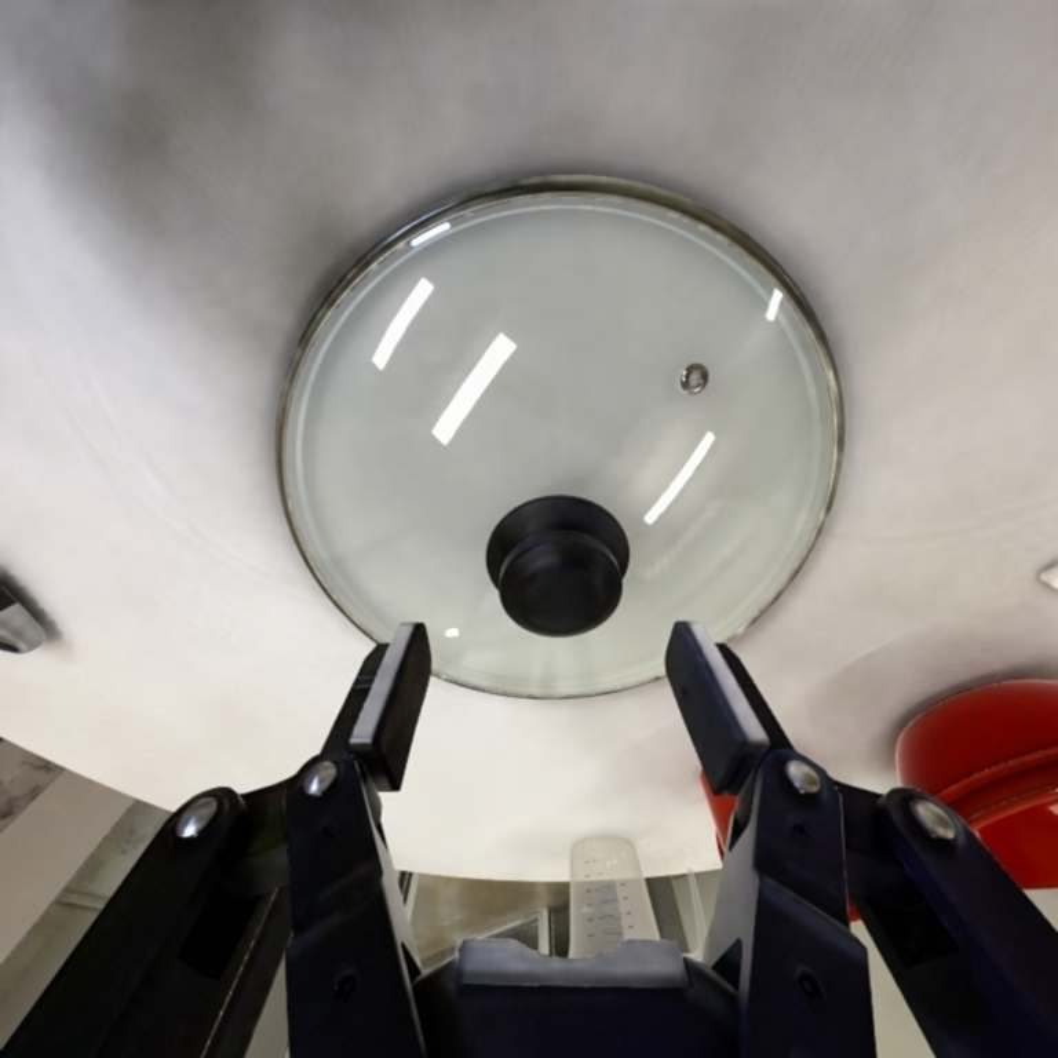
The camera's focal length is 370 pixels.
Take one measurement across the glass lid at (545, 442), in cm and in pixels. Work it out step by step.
True size ≈ 23.0 cm
Endpoints: (310, 571), (808, 300)
Size in the image = √((808 − 310)² + (571 − 300)²) = 567 px
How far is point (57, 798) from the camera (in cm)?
86.6
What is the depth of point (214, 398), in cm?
15.4
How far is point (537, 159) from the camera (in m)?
0.116
